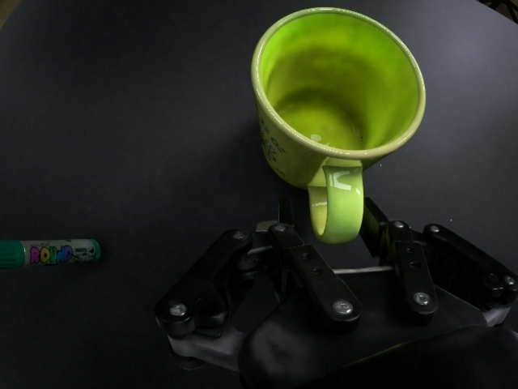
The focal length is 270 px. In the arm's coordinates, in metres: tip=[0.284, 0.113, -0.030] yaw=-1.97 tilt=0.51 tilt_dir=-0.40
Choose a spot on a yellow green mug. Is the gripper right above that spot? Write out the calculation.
Yellow green mug: pixel (355, 80)
Spot straight below the gripper: (320, 212)
Gap right in the picture: about 0.026 m
Gap up in the picture: about 0.088 m
Picture right, in the arm's axes = (cos(yaw), sin(yaw)) = (cos(-1.97), sin(-1.97)) = (-0.389, -0.921)
Picture up, in the arm's axes = (-sin(yaw), cos(yaw)) = (0.921, -0.389)
Move = gap right * picture right + gap up * picture up = 0.026 * (-0.389, -0.921) + 0.088 * (0.921, -0.389) = (0.071, -0.058) m
Target = tip + move = (0.284, 0.113) + (0.071, -0.058) = (0.355, 0.055) m
Distance to move = sqrt(0.071^2 + (-0.058)^2) = 0.092 m
Lined up (within 0.02 m)? 0.092 >= 0.02, so no
